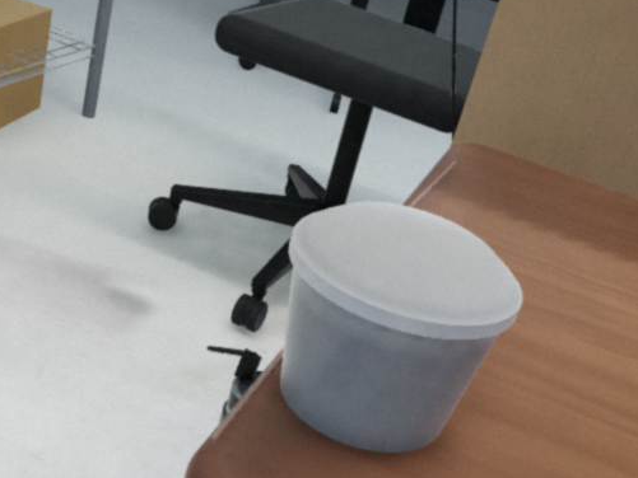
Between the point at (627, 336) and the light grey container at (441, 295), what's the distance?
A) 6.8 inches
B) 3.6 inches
A
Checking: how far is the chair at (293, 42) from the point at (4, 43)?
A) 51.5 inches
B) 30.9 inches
B
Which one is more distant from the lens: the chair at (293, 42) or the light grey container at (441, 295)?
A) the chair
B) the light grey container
A
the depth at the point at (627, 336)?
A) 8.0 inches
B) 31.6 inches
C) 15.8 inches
C
